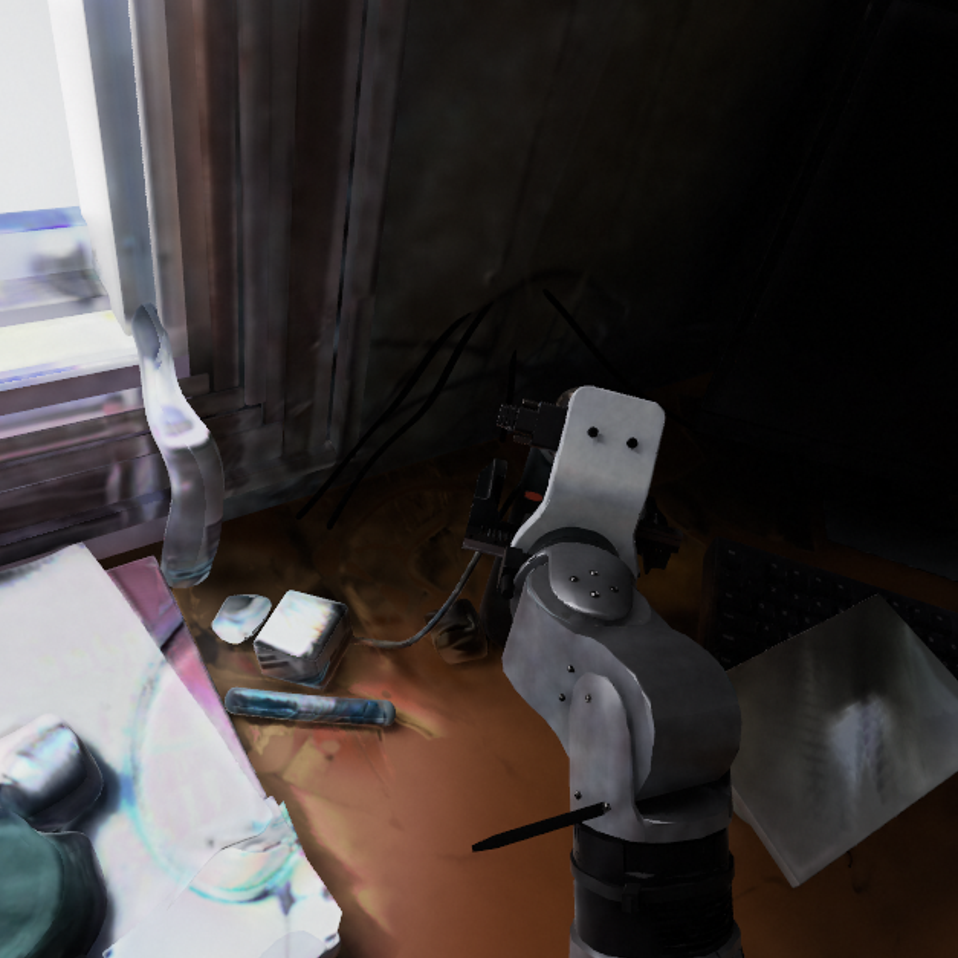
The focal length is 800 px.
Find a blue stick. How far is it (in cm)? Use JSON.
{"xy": [255, 700], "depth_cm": 50.8}
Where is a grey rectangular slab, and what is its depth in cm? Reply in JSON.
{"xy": [841, 705], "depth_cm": 47.0}
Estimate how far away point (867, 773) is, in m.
0.444
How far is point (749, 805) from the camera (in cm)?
41.7
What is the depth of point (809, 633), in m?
0.501
